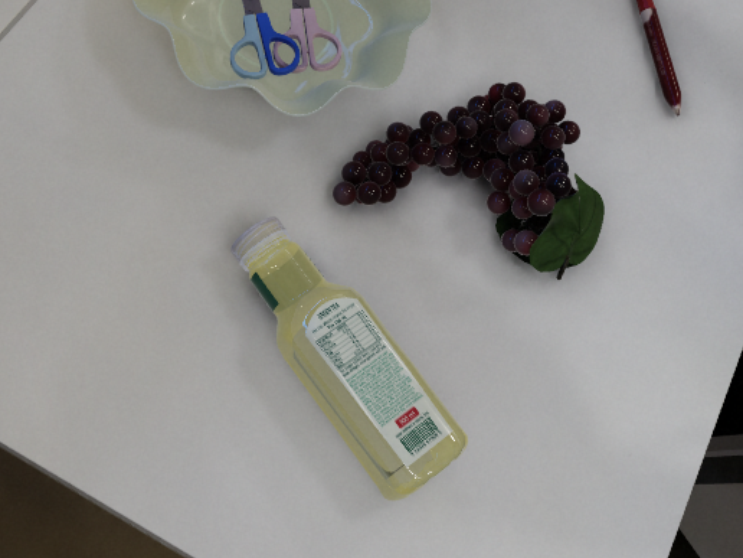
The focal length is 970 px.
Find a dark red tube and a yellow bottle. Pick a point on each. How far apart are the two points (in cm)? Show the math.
Dark red tube: at (658, 42), depth: about 82.9 cm
Yellow bottle: at (346, 358), depth: about 61.8 cm
Difference in the image plane: about 35.6 cm
Depth difference = 82.9 - 61.8 = 21.1 cm
Distance = sqrt(difference in the image plane^2 + depth difference^2) = sqrt(35.6^2 + 21.1^2) = 41.4 cm
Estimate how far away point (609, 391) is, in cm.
71.3
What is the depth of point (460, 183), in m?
0.752
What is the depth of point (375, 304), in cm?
70.0
